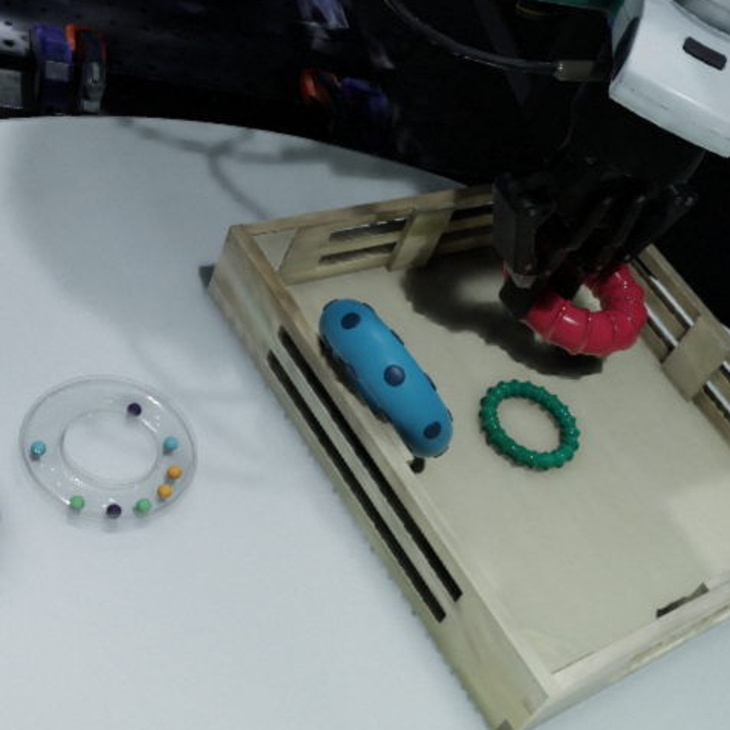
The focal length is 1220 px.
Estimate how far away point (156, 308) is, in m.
0.670
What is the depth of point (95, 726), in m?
0.510
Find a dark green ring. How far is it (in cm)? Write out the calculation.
Pixel: (521, 452)
Opposite edges: (485, 395), (573, 454)
Span in pixels = √((573 − 485)² + (454 − 395)²) = 106 px
Real span ≈ 6.2 cm
Distance = focal length × real span / span in pixels = 1220 × 6.2 / 106 = 71.4 cm
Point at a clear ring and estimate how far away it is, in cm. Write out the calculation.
Pixel: (150, 418)
Opposite edges: (17, 451), (197, 451)
Span in pixels = 197 − 17 = 180 px
Real span ≈ 8.2 cm
Distance = focal length × real span / span in pixels = 1220 × 8.2 / 180 = 55.6 cm
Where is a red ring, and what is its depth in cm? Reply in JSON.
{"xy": [611, 282], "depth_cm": 75.7}
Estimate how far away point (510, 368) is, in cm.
74.8
